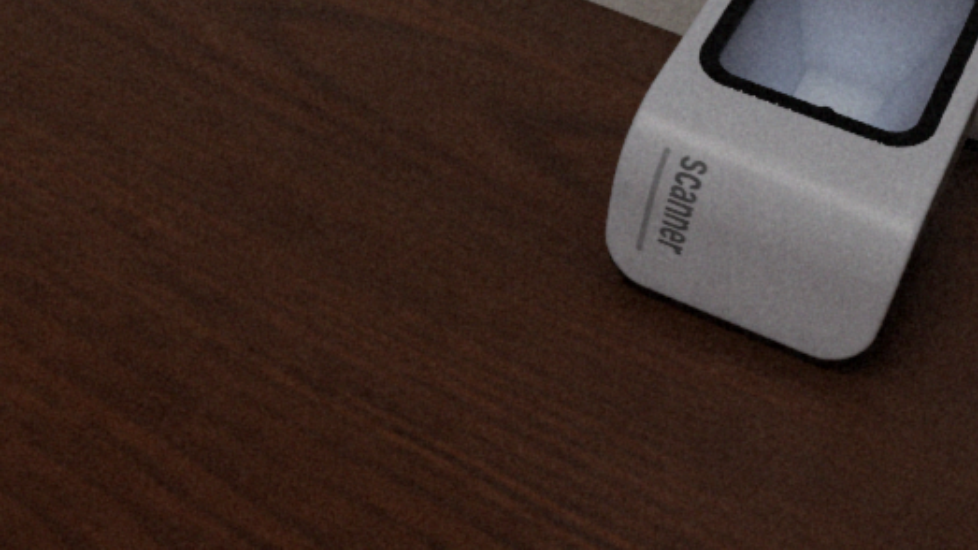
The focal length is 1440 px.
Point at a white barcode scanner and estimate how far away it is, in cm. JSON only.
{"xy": [771, 212], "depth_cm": 41.0}
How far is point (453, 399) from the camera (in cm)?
38.8
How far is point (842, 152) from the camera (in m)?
0.41
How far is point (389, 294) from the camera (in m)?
0.42
